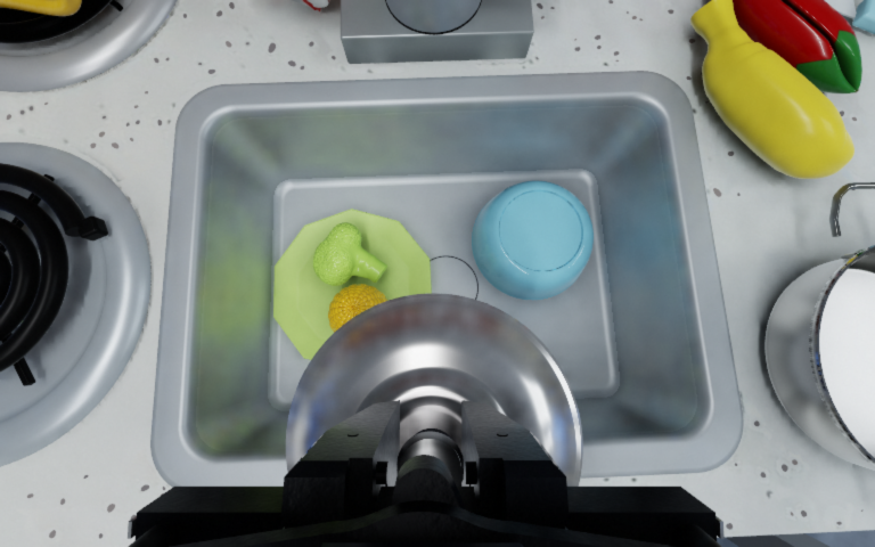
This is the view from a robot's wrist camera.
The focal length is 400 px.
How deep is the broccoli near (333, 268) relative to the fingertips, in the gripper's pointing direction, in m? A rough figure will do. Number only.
0.11
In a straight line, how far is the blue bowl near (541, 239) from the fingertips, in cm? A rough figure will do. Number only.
15
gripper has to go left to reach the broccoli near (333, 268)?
Yes.
